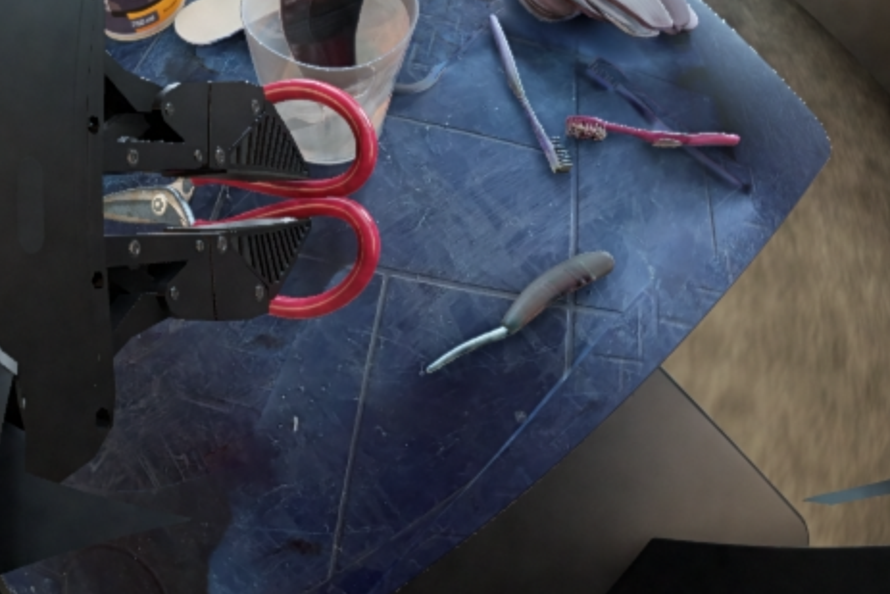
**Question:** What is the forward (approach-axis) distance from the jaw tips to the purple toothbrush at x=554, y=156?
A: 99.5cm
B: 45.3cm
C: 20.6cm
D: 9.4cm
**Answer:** C

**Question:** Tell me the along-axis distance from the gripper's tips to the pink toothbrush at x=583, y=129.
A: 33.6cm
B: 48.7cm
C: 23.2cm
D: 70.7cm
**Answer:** C

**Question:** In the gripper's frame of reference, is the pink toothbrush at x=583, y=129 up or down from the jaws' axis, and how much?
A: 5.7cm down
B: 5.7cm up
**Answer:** B

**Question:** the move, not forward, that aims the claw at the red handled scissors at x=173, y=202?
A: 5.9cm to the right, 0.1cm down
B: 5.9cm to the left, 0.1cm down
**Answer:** B

